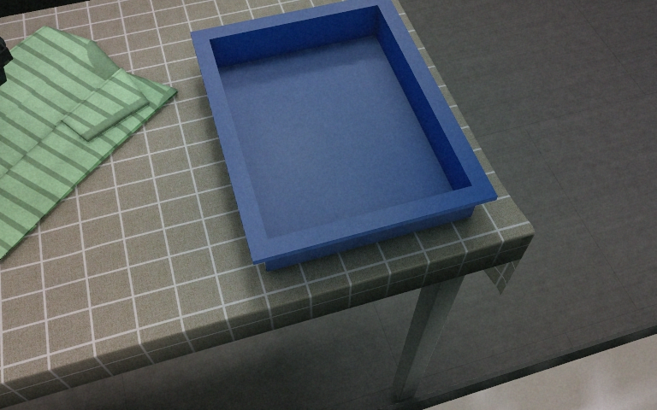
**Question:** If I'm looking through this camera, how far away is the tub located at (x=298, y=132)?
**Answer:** 0.830 m

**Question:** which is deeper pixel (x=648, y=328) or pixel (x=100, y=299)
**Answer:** pixel (x=648, y=328)

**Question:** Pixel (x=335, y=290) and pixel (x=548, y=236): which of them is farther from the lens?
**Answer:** pixel (x=548, y=236)

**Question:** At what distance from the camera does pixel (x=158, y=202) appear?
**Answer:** 0.775 m

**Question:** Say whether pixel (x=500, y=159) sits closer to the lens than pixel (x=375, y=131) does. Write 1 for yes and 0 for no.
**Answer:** 0

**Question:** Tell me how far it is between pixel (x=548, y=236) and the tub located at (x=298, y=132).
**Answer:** 1.008 m

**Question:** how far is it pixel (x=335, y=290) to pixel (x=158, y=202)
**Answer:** 0.247 m

